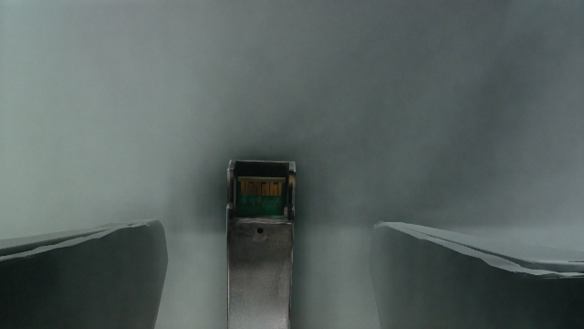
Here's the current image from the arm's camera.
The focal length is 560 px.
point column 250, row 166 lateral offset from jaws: left by 0.4 centimetres
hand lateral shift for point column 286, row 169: right by 0.4 centimetres
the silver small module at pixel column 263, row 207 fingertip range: 0.8 centimetres
